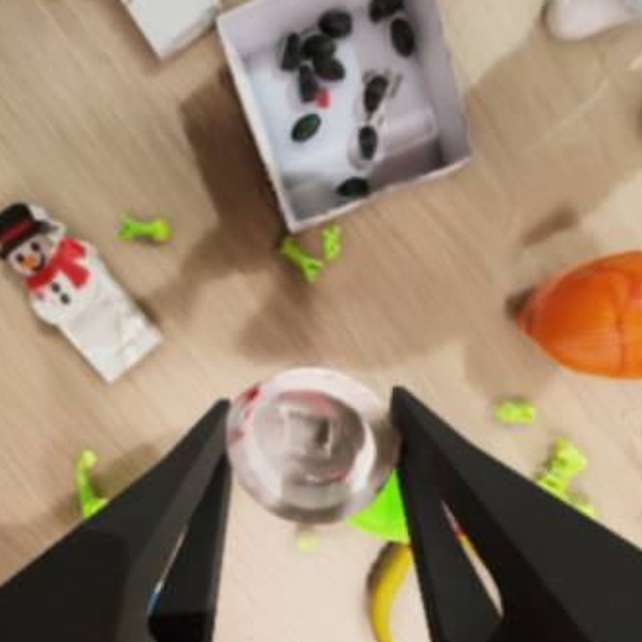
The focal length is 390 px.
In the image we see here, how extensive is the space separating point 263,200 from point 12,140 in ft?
0.35

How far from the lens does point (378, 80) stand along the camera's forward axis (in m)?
0.16

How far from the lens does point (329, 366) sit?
0.599 feet

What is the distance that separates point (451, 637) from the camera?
0.08 m

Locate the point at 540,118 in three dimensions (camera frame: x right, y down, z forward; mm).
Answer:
(89, -81, 176)

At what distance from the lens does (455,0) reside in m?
0.17

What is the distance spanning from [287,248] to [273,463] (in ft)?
0.30

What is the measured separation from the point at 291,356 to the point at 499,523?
13.3 cm

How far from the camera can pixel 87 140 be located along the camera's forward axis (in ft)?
0.54

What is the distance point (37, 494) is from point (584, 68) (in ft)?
1.02

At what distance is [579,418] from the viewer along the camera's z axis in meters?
0.19

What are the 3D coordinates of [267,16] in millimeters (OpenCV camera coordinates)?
(-21, -105, 146)

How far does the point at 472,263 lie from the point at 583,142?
65mm

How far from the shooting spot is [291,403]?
0.11 m

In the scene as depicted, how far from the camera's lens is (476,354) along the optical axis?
0.610 feet

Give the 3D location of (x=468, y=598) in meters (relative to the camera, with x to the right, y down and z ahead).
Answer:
(0.031, 0.061, 0.082)

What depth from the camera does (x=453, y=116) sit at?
15.4 cm

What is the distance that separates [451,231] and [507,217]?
0.03 m
